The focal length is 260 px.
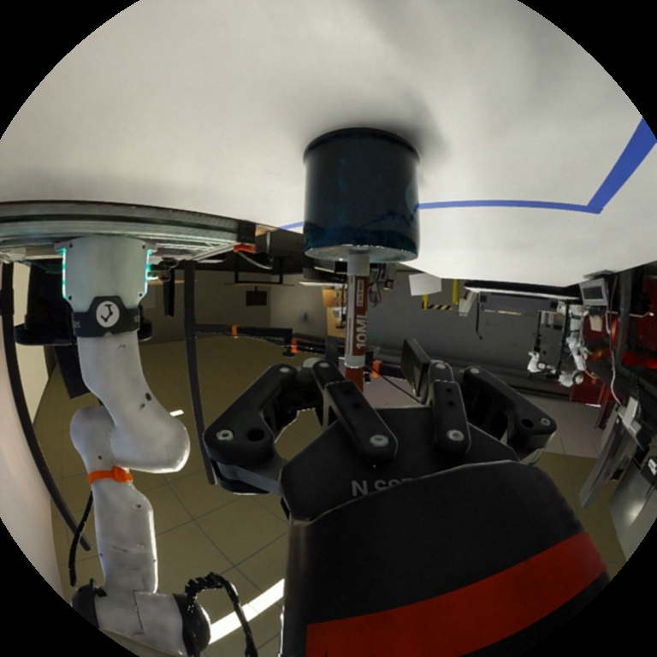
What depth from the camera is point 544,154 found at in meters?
0.12

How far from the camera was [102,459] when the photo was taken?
27.1 centimetres

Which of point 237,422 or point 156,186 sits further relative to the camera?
point 156,186

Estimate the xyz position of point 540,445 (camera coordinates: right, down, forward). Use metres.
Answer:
(0.085, 0.047, 0.073)

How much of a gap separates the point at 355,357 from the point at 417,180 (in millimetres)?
154

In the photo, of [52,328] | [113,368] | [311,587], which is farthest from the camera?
[52,328]

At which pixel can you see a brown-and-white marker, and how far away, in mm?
(363,265), 201 mm

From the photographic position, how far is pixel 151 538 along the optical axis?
256 mm

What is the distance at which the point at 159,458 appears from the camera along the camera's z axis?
30.7cm

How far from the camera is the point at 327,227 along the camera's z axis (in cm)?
17.0

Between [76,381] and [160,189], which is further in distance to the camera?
[76,381]

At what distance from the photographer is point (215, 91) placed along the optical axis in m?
0.10

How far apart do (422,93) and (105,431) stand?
1.797 ft

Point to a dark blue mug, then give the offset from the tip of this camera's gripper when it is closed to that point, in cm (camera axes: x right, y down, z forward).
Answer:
(352, 195), offset (-1.1, -10.4, -1.3)

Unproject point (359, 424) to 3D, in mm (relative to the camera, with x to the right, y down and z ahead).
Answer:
(10, 30, 79)

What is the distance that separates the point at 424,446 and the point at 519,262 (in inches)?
30.38

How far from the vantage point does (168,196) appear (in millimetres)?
258

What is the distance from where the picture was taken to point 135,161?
0.16 m

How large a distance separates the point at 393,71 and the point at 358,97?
32 mm
